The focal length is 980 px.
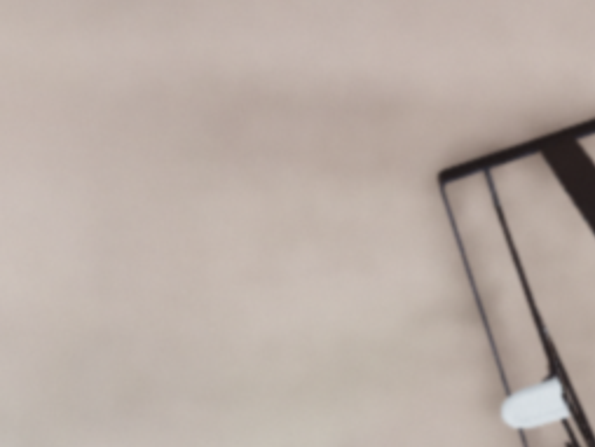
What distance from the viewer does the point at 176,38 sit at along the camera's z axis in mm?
503

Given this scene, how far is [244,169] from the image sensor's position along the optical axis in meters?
0.537

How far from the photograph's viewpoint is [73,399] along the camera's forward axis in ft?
1.984

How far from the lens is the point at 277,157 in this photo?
1.752ft

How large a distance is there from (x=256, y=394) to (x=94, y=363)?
0.101 m

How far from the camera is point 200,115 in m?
0.522

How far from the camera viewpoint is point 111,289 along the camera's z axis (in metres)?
0.569

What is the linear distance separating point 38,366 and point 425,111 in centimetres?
27.7

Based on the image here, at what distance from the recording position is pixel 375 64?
512 mm

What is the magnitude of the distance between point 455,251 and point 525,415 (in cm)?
16.4

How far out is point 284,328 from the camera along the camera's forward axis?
0.584 metres

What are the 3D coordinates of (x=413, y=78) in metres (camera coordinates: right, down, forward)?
(0.060, -0.075, 0.515)

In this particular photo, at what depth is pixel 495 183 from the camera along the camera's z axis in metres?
0.544

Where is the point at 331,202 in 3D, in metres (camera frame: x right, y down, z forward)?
(0.019, -0.011, 0.547)

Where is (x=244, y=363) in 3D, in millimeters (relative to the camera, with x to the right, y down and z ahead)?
(-32, 86, 595)

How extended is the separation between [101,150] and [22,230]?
69 mm
